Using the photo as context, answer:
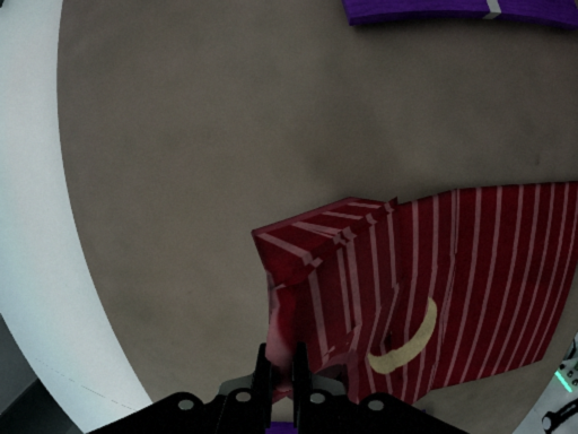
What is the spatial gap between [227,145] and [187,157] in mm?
46

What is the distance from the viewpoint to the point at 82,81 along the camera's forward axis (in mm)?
255

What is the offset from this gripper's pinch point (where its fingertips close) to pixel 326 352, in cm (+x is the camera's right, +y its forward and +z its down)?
(2.7, 3.9, 1.8)

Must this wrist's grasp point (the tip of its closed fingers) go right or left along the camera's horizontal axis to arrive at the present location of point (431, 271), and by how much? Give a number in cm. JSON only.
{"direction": "right", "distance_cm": 14.0}

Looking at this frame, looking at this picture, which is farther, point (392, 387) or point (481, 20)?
point (392, 387)

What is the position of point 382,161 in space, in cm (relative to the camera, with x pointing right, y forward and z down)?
(8.4, 23.5, -5.1)

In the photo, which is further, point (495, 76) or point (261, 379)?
point (495, 76)

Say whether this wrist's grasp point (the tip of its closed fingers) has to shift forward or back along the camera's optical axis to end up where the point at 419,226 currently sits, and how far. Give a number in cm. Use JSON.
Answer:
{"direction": "forward", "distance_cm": 9.8}

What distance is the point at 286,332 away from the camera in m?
0.106

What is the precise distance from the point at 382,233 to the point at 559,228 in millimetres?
252

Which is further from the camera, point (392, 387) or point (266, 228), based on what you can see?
point (392, 387)

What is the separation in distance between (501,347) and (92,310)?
647 millimetres

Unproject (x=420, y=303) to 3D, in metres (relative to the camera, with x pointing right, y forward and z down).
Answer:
(0.133, 0.246, 0.087)

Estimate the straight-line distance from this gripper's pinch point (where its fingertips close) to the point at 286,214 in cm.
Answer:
16.1

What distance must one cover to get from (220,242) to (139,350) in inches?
11.13

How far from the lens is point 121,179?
0.933 ft

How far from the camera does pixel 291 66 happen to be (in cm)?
22.3

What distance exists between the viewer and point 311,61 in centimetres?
21.9

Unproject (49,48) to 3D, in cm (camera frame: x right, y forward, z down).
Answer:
(-37.1, 24.8, -26.1)

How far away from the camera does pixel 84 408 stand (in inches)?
23.06

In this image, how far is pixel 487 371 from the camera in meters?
0.281

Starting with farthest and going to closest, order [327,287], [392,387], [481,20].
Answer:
1. [392,387]
2. [481,20]
3. [327,287]

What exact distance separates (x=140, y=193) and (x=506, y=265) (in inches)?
16.78

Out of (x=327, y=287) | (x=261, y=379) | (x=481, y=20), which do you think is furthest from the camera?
(x=481, y=20)

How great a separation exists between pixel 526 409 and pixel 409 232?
0.548m

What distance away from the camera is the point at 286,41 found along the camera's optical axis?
0.216 m

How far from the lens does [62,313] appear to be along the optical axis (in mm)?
407
